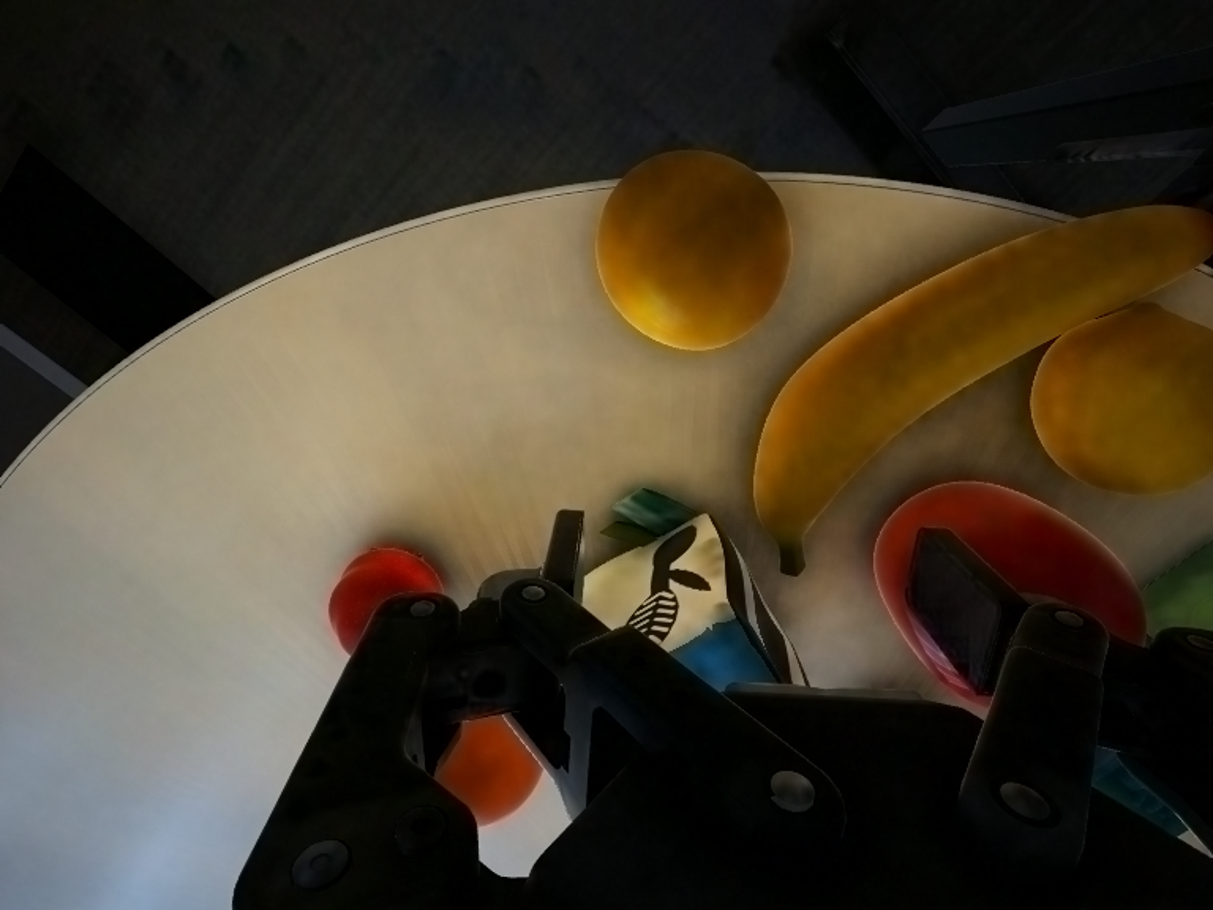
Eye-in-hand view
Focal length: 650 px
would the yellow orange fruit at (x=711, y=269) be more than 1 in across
Yes.
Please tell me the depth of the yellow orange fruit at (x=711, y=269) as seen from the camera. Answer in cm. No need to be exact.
Estimated at 18 cm.
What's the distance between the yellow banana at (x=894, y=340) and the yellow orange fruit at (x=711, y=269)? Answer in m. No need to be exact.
That's roughly 0.07 m.
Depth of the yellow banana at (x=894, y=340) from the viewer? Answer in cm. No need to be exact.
Close to 21 cm.
